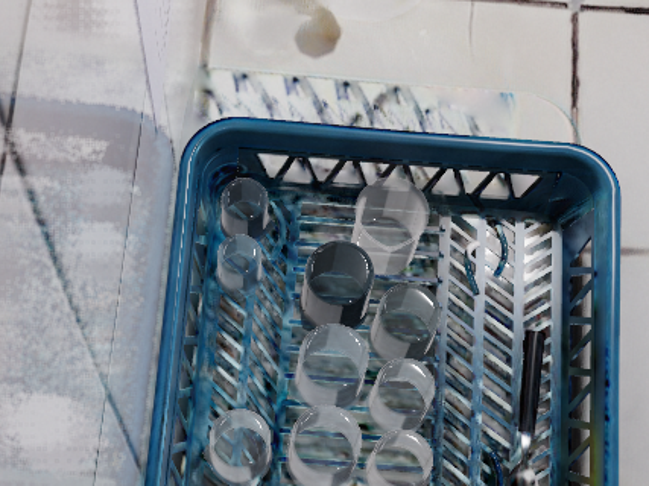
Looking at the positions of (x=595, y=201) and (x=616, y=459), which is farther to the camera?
(x=595, y=201)

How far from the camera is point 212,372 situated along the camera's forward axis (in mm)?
969

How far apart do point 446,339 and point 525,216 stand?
0.112 metres

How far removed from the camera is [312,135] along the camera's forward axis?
95.9 centimetres

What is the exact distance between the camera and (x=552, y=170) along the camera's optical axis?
97.6 centimetres

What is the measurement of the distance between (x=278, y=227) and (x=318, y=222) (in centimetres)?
2.9

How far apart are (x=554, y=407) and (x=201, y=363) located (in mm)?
247

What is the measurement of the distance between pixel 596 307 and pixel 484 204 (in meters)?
0.124

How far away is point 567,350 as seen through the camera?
97.7 centimetres

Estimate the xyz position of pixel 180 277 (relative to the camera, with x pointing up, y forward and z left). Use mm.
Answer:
(-22, 916, 94)

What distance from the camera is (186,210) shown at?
93.2 centimetres

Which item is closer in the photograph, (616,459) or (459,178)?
(616,459)

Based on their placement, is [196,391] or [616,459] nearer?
[616,459]

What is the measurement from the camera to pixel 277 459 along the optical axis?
0.951m

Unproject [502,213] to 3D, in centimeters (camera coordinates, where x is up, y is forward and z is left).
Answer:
(2.2, 102.0, -13.0)

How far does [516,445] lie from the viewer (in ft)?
3.156

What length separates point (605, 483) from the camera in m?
0.885
